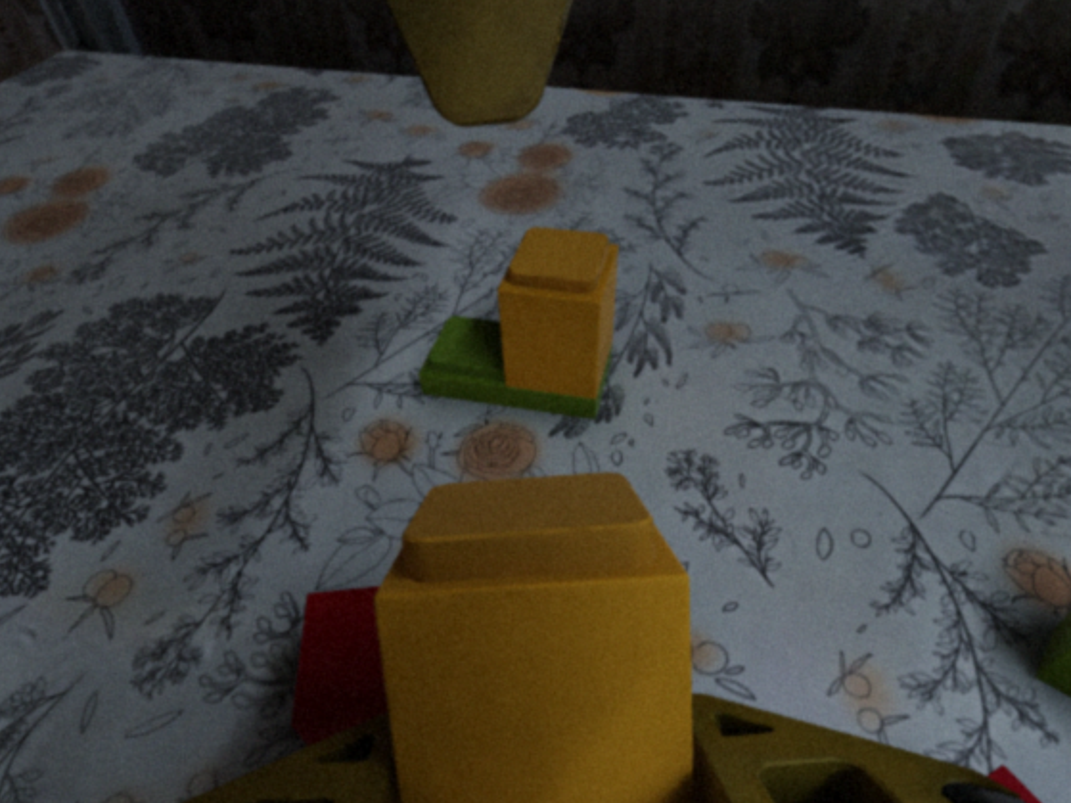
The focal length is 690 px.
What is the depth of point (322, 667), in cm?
14.9
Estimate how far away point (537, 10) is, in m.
0.100
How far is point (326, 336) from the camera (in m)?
0.276
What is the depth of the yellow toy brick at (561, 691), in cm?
7.0
